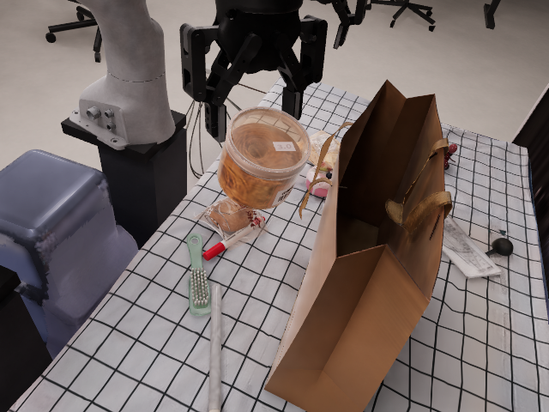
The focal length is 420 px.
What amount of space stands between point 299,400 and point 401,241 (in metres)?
0.26

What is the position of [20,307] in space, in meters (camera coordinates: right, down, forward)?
(-0.392, 0.156, 0.646)

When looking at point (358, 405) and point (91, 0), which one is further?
point (91, 0)

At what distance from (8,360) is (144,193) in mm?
422

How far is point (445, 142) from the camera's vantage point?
21.16 inches

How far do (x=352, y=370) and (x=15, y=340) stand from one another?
52.9 centimetres

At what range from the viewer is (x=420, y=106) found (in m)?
0.64

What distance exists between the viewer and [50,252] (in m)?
0.72

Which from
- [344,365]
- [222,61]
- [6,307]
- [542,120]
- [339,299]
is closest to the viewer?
[222,61]

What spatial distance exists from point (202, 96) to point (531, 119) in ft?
4.72

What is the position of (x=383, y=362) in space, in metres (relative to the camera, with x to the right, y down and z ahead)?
(0.115, 0.165, 0.442)

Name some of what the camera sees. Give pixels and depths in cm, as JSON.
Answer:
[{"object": "bread", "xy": [246, 227], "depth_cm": 74.0}, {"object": "green utensil", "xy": [198, 303], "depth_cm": 64.1}, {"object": "black measuring spoon", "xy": [504, 248], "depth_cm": 81.9}, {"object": "white packet", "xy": [457, 244], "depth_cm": 82.3}, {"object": "brown paper bag", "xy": [375, 267], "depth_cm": 42.1}, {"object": "clear tube", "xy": [214, 387], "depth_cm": 55.6}]

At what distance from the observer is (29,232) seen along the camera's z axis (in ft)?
2.27

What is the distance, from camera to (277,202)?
0.43 m

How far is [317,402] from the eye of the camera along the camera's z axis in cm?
55.4

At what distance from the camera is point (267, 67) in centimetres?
38.4

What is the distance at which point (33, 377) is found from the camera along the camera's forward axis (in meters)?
0.75

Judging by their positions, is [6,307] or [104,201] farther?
[104,201]
